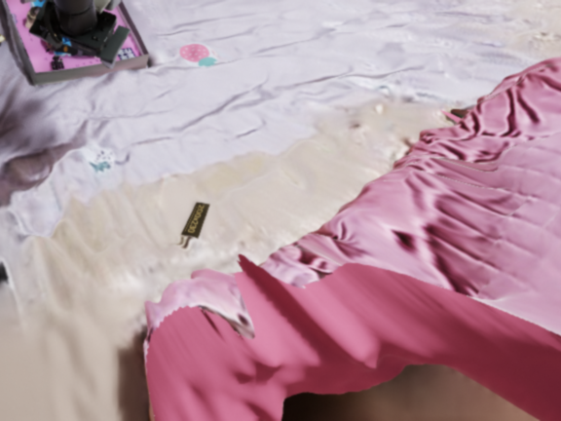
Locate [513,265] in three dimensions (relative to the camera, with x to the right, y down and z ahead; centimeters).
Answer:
(34.4, 8.1, 119.2)

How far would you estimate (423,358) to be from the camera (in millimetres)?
1105

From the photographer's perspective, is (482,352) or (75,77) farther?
(75,77)

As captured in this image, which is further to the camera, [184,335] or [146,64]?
[146,64]

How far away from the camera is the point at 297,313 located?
112.9 cm

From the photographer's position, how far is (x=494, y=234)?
1279 mm

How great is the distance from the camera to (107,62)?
125.1 cm

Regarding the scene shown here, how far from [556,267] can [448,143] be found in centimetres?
42.7

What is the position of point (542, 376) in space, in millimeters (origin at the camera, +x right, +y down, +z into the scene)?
(344, 217, 1057)

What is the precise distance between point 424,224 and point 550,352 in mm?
337

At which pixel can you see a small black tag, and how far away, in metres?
(198, 215), 1.415 metres

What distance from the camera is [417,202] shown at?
133.4cm

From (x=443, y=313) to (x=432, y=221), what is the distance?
26.8 cm

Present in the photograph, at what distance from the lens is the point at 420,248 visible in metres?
1.271

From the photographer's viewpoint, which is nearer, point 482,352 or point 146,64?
point 482,352

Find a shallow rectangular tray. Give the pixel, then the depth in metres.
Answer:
(60, 75), 1.531 metres

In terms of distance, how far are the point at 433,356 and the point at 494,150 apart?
1.728ft

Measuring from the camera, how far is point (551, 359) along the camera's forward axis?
1.036 m

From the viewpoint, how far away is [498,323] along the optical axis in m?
1.046
